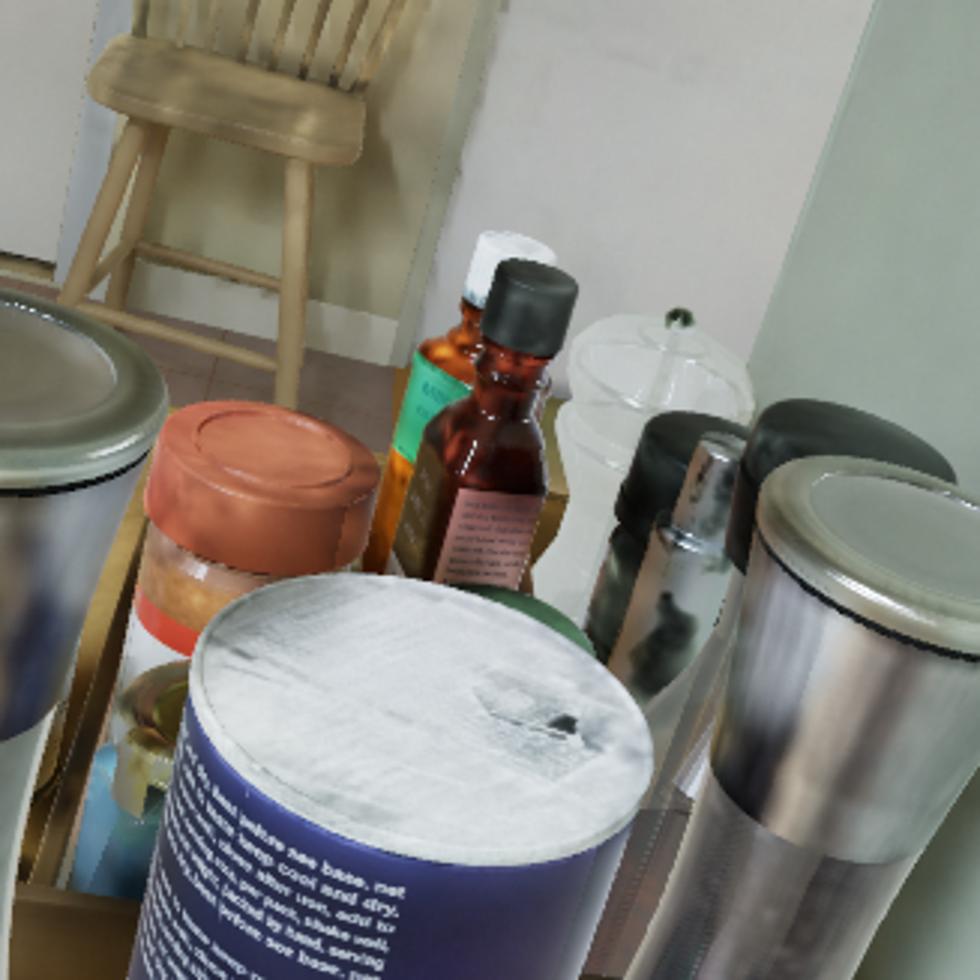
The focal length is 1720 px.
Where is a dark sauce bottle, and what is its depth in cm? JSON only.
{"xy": [472, 525], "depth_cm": 52.9}
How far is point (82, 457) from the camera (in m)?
0.251
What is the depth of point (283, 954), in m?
0.288
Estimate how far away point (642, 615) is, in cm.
45.0
